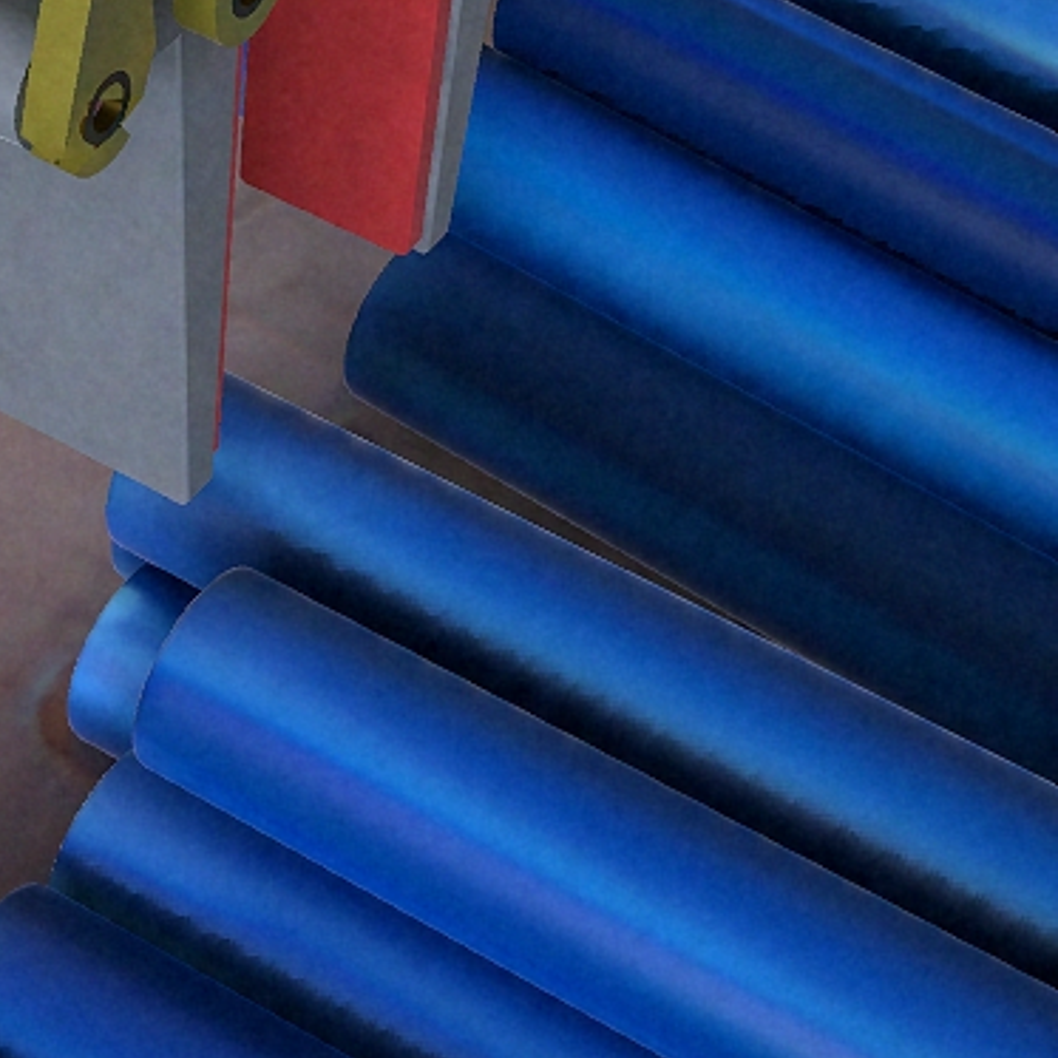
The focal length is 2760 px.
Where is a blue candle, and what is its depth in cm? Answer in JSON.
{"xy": [480, 866], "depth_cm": 26.4}
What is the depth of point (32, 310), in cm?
25.9
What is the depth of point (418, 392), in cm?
34.2
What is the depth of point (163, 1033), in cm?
26.5
